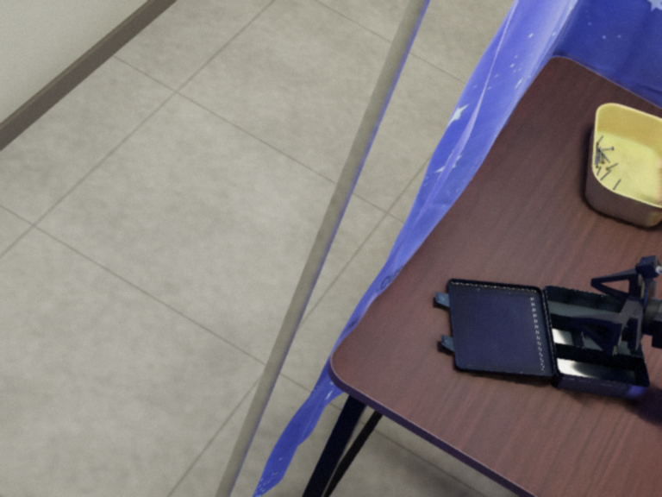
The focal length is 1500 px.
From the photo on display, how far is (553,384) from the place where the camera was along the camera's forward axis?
2306mm

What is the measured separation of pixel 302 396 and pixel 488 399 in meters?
0.92

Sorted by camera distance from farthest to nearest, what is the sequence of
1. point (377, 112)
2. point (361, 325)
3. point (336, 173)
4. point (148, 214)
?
point (336, 173), point (148, 214), point (361, 325), point (377, 112)

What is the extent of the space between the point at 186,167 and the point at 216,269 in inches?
12.40

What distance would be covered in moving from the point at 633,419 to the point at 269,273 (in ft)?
3.98

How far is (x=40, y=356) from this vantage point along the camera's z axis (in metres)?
3.01

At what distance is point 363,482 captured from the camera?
3.02 metres

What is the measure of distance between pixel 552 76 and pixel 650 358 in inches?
26.86

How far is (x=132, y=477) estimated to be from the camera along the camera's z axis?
9.442 feet

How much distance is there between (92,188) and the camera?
3369mm

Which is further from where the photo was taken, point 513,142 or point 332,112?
point 332,112

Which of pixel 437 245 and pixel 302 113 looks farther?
pixel 302 113

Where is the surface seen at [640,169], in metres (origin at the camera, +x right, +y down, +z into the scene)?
(0.564, -0.144, 2.735)

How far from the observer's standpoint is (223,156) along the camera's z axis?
3.56 meters

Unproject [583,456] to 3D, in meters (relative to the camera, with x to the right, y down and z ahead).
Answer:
(0.376, 0.309, 2.233)

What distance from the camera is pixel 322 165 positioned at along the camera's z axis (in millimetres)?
3633

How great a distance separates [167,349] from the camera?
3.11 m

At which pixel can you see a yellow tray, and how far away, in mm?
(617, 130), 2772 mm
